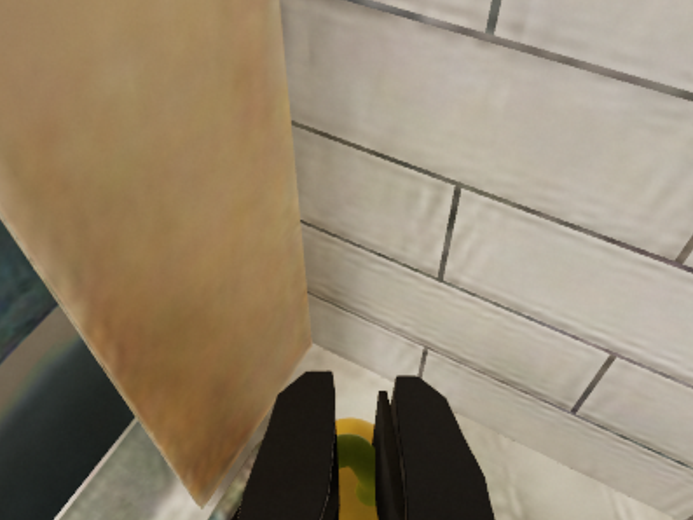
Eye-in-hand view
1. i need the depth for the surface at column 599, row 14
10.7cm
2. How much extra depth does the surface at column 53, row 337 have over the surface at column 582, row 109?
24.9cm
3. camera to the surface at column 28, row 82 distance pls
8.8cm
